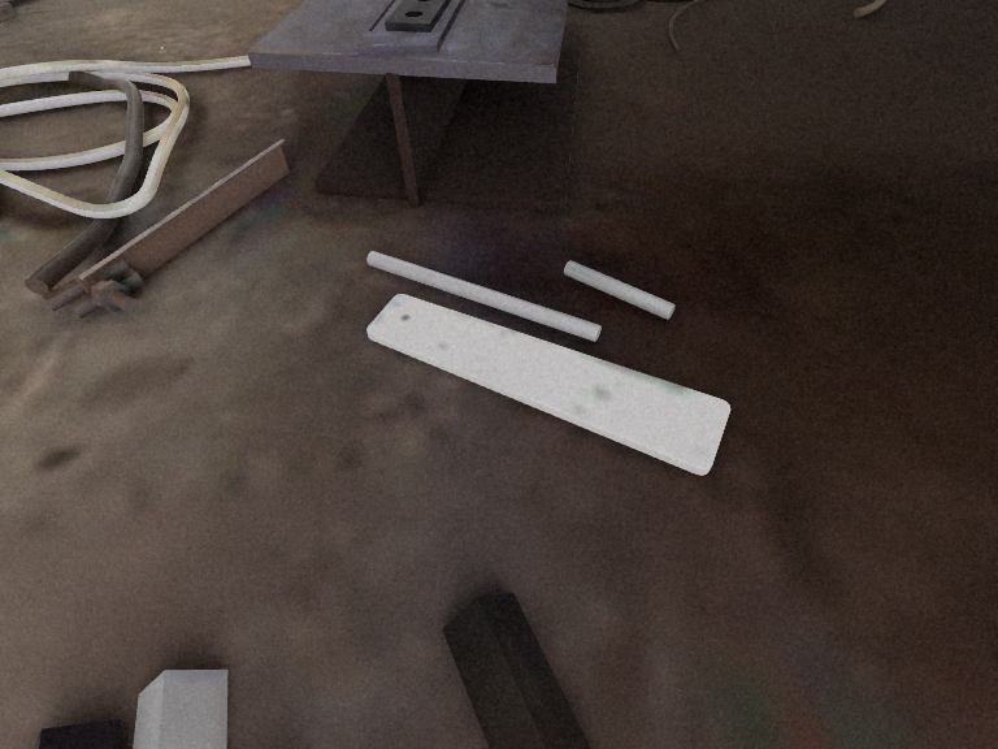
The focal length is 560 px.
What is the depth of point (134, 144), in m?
0.463
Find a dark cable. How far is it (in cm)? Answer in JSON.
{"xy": [127, 169], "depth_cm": 44.2}
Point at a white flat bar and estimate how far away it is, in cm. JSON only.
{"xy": [515, 355], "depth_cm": 31.4}
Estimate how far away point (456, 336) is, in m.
0.325
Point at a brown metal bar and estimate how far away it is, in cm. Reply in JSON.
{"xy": [204, 211], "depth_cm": 39.9}
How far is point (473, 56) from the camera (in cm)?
35.1
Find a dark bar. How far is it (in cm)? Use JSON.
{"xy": [503, 685], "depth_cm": 20.0}
